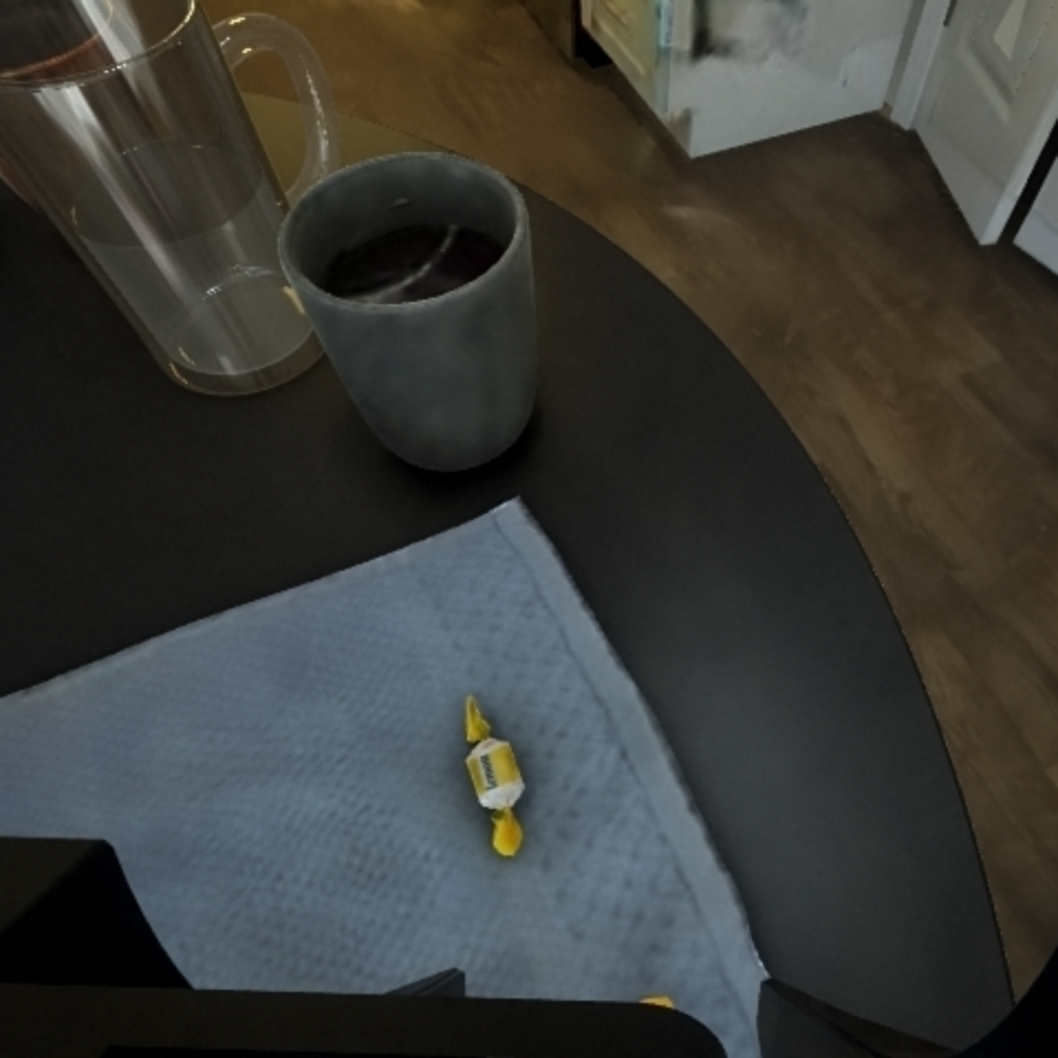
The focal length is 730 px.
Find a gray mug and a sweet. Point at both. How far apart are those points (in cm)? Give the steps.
Gray mug: pixel (419, 366), depth: about 26.5 cm
Sweet: pixel (497, 768), depth: about 25.4 cm
Gap across the image: about 14.4 cm
Depth gap = 26.5 - 25.4 = 1.1 cm
Total distance = sqrt(gap across the image^2 + depth gap^2) = sqrt(14.4^2 + 1.1^2) = 14.4 cm
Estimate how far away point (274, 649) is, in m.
0.287
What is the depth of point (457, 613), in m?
0.297
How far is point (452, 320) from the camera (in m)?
0.252
